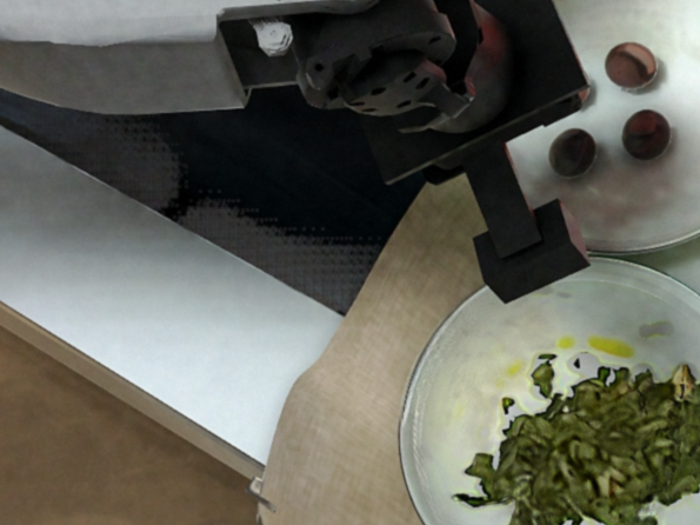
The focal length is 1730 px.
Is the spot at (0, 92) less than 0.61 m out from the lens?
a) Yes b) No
b
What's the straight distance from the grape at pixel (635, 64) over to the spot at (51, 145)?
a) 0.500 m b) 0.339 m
b
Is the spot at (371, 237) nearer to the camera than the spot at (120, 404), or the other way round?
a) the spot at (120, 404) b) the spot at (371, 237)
b
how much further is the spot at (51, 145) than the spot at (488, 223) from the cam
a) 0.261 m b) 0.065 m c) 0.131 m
a
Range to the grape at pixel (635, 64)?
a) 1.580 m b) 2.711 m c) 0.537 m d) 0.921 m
d
